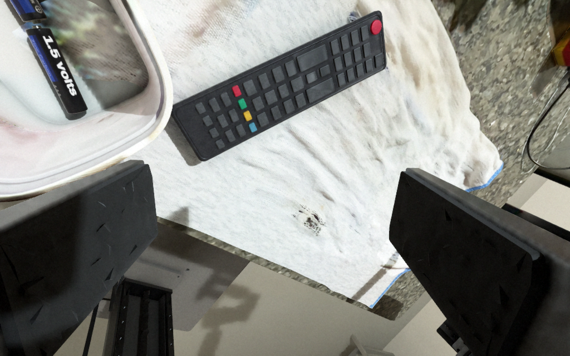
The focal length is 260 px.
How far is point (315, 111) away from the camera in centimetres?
22.8

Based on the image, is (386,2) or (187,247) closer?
(386,2)

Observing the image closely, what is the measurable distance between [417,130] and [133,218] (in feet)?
0.976

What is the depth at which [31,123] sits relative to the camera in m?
0.144

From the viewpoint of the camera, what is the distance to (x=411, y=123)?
0.917 ft

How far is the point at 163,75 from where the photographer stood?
103 millimetres

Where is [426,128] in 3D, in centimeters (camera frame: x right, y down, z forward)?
(16.0, -5.6, 29.3)

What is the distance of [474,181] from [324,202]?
25.2 centimetres

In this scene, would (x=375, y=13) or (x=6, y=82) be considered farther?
(x=375, y=13)

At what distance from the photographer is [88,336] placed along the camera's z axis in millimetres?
593

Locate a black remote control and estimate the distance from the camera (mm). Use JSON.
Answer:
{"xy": [275, 89], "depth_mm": 183}

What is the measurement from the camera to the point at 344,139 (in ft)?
0.827

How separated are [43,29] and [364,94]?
0.224m

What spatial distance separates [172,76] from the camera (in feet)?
0.555

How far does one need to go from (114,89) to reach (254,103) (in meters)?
0.087

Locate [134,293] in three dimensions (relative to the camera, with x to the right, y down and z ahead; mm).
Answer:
(-414, 320, 710)

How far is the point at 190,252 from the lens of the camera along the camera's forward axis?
2.593 ft

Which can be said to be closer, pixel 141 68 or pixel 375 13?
pixel 141 68
